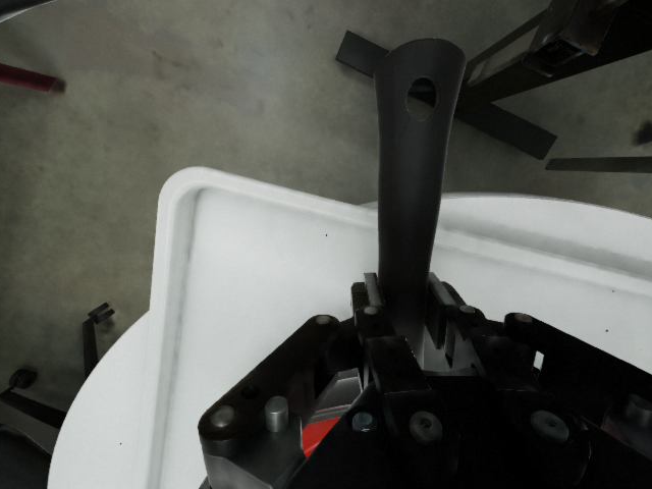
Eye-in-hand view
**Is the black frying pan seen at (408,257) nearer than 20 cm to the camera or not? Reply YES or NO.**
YES

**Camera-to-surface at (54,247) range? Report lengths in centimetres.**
105.1

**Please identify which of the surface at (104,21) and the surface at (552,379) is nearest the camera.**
surface at (552,379)

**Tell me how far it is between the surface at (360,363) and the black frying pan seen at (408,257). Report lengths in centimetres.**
4.6

